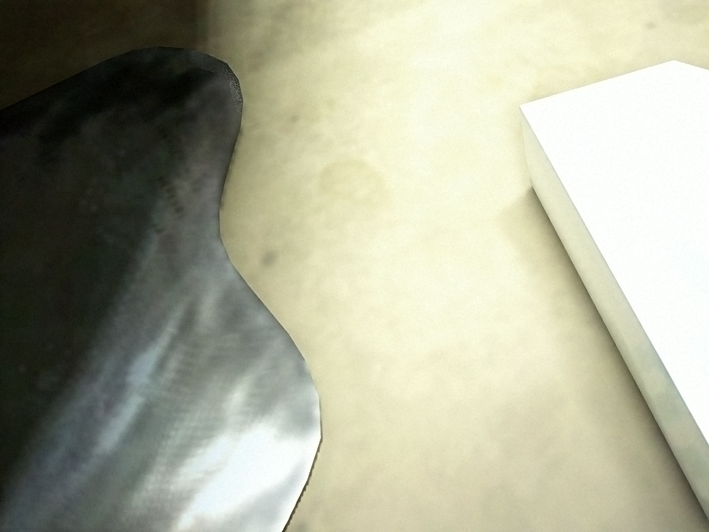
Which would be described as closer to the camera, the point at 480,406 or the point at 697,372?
the point at 697,372

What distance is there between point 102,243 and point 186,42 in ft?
0.189

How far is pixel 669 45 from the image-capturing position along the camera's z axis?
155 mm

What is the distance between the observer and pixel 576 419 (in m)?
0.123

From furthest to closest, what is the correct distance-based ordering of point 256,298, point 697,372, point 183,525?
1. point 256,298
2. point 183,525
3. point 697,372

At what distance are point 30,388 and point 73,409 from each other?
11 millimetres

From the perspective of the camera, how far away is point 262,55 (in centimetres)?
18.4

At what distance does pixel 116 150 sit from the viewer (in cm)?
17.6

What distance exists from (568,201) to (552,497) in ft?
0.140

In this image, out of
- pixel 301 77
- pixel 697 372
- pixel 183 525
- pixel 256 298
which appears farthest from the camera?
pixel 301 77

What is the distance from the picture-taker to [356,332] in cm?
14.1

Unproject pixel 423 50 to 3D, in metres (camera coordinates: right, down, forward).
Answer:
(0.014, -0.045, 0.171)

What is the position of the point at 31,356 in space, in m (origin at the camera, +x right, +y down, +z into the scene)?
(-0.060, 0.017, 0.152)

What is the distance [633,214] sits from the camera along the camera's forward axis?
0.114 m

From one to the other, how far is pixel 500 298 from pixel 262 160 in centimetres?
5.9

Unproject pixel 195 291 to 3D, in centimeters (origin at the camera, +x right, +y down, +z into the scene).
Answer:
(-2.9, 0.5, 15.1)

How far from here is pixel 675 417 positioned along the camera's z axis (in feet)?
0.349

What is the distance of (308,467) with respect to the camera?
0.424 feet

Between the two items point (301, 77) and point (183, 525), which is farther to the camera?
point (301, 77)

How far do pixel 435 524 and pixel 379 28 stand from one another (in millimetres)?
106

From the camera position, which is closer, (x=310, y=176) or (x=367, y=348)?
(x=367, y=348)

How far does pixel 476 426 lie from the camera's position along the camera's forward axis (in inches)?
4.98
